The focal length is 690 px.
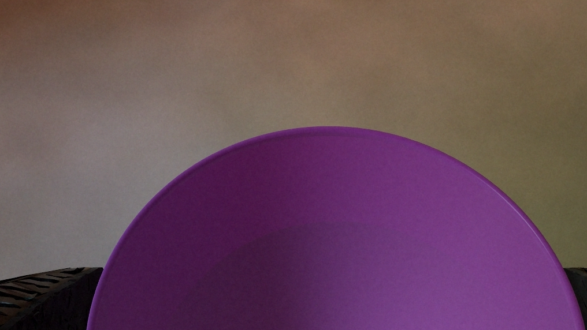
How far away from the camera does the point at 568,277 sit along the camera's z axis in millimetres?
116

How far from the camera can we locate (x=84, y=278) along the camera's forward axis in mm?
110

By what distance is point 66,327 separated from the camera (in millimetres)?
102

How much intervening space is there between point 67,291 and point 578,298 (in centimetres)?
8.1

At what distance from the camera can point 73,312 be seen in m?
0.105

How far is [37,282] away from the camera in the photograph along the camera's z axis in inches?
4.14

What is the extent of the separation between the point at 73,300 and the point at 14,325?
20 mm

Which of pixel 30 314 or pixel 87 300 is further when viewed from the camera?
pixel 87 300

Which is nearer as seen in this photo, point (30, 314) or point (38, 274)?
point (30, 314)

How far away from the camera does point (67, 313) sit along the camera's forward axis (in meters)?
0.103

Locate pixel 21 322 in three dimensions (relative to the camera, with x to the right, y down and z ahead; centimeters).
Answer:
(-3.4, 2.0, 8.7)

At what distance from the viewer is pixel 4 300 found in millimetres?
95

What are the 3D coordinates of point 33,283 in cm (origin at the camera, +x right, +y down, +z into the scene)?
(-3.9, 1.8, 10.4)

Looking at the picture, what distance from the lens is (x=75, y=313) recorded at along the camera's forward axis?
10.6 centimetres

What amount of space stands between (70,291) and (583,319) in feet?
0.265

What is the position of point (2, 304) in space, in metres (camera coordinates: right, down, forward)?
(-0.040, 0.019, 0.094)

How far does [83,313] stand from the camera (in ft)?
0.361
